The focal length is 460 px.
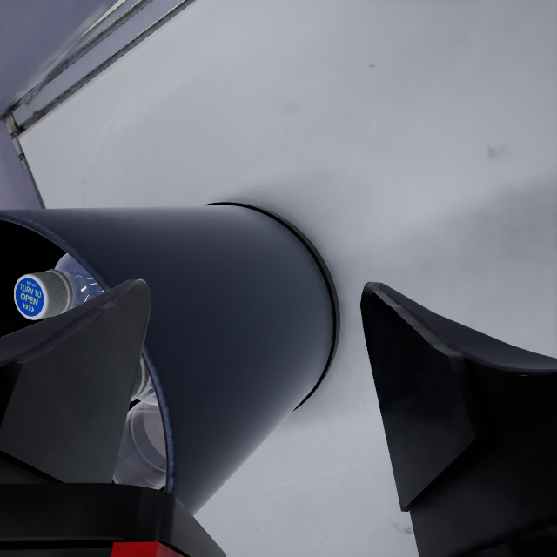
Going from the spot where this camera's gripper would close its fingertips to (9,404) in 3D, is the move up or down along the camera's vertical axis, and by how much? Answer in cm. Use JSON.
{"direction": "down", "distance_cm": 2.1}

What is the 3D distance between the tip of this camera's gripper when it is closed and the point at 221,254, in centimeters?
16.1

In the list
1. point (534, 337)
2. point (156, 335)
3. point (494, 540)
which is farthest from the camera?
point (534, 337)

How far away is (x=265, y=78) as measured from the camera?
43.8 cm

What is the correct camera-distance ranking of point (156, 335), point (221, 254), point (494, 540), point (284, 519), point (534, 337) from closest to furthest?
point (494, 540) → point (156, 335) → point (221, 254) → point (534, 337) → point (284, 519)

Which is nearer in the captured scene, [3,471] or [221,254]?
[3,471]

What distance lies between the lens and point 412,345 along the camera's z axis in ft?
0.341

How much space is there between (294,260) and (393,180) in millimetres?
115

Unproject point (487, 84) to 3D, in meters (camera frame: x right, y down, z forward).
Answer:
(0.168, -0.155, 0.367)

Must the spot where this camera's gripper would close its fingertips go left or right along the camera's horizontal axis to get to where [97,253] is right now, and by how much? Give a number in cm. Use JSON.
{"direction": "left", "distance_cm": 7.9}

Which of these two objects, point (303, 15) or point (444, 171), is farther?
point (303, 15)

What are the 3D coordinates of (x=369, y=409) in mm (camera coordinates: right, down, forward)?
(88, 127, 444)

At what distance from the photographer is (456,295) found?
0.399m

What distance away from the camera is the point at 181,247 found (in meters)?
0.275

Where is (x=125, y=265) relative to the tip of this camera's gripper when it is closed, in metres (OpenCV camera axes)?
(-0.068, -0.006, 0.081)

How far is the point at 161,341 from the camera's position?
21.3cm

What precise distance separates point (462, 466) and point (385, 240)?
1.123ft

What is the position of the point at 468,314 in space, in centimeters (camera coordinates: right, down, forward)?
(16.5, 3.1, 39.7)

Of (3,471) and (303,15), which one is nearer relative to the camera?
(3,471)

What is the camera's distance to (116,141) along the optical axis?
0.515 m

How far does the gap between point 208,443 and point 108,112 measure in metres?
0.419

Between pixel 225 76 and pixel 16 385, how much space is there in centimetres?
43.6

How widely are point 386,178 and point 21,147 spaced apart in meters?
0.471

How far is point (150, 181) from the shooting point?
50.5cm

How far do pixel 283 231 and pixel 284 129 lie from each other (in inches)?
4.02

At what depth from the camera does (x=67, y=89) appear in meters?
0.548

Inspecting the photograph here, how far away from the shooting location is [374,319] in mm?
136
